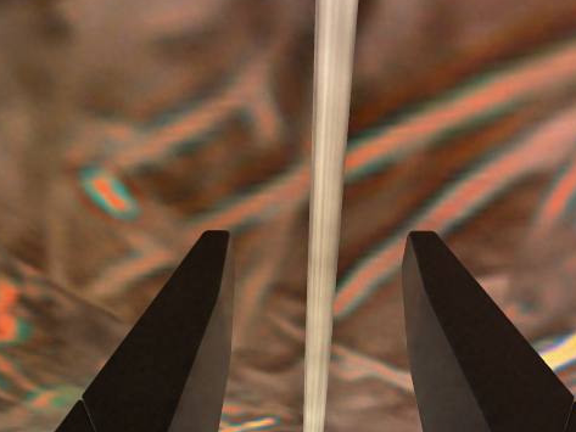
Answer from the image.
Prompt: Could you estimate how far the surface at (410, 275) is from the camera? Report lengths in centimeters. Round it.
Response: Roughly 9 cm

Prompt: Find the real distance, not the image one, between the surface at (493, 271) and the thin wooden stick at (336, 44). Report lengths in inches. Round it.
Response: Roughly 2 in

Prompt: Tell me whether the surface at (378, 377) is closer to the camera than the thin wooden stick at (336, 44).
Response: No

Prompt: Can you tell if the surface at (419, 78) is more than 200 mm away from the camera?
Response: No

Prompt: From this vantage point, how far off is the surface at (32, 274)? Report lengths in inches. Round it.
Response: Roughly 4 in

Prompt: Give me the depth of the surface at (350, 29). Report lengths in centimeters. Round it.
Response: Roughly 7 cm

